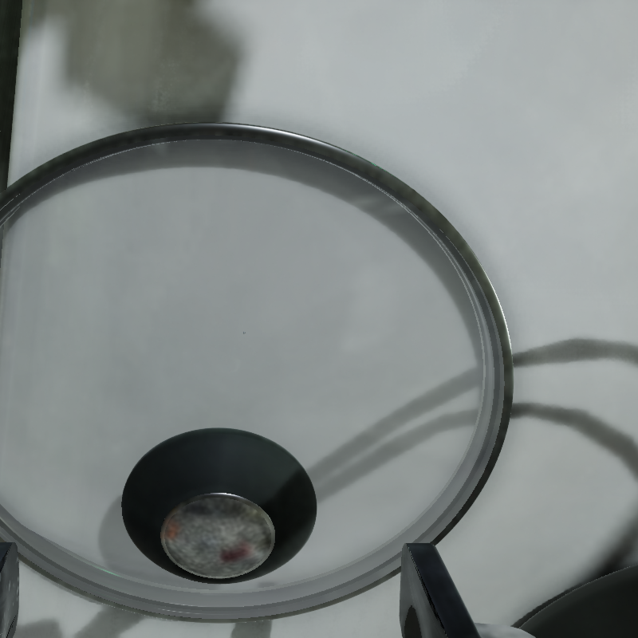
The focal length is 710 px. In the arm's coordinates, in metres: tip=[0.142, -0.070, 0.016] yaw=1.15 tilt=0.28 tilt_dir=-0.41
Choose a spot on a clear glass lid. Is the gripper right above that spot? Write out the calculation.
Clear glass lid: pixel (250, 281)
Spot straight below the gripper: (219, 524)
Gap right in the image ~ 0.008 m
Gap up in the image ~ 0.051 m
Image right, in the arm's axes = (cos(yaw), sin(yaw)) = (cos(1.15), sin(1.15)) = (0.408, 0.913)
Image up, in the arm's axes = (-sin(yaw), cos(yaw)) = (-0.913, 0.408)
Move = gap right * image right + gap up * image up = 0.008 * (0.408, 0.913) + 0.051 * (-0.913, 0.408) = (-0.043, 0.028) m
New position = tip + move = (0.142, -0.070) + (-0.043, 0.028) = (0.099, -0.042) m
Length of the move = sqrt((-0.043)**2 + 0.028**2) = 0.051 m
Lined up (within 0.02 m)? 0.051 >= 0.02, so no
